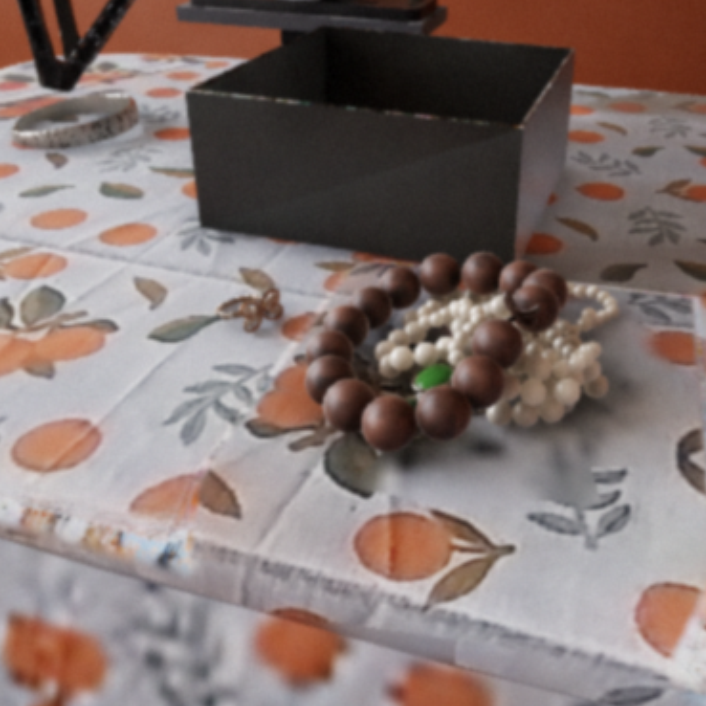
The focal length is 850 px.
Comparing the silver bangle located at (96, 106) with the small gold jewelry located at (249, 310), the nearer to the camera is the small gold jewelry.
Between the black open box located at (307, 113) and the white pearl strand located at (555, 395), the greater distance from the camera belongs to the black open box.
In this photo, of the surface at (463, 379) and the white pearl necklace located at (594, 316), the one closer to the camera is the surface at (463, 379).
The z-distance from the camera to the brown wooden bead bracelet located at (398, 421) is 9 inches.
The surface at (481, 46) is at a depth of 16 inches.
